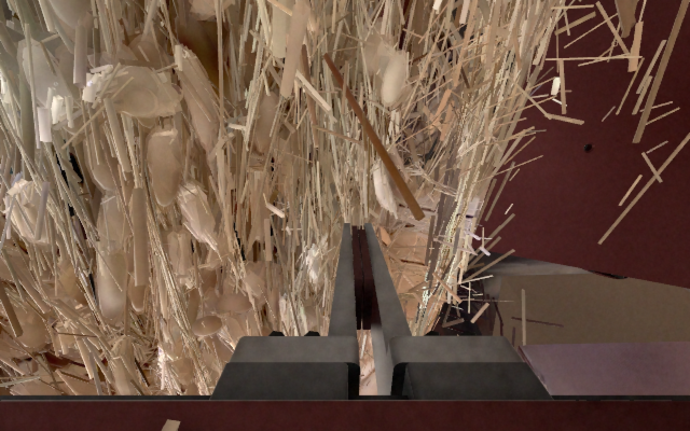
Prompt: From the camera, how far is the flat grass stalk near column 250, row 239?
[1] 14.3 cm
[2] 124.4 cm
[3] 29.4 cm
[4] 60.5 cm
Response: [1]

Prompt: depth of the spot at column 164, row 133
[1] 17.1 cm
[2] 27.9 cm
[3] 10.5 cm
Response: [3]

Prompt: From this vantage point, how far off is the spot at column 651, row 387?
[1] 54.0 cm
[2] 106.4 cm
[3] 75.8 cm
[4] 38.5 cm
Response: [4]

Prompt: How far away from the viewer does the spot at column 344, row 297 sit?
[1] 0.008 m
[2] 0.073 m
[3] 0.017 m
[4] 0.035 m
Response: [2]

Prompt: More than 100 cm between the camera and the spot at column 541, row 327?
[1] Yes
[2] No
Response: [2]

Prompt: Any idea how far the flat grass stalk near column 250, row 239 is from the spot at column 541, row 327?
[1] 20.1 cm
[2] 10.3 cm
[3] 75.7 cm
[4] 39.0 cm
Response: [3]

